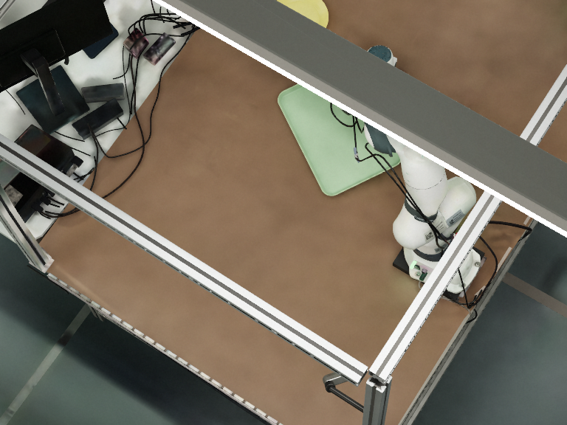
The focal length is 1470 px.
- the screen at [21, 59] observed depth: 432 cm
- camera range to the black box at [111, 111]: 454 cm
- camera range to the spot at pixel [107, 364]: 503 cm
- spatial distance the screen at [21, 59] to the black box at [111, 111]: 36 cm
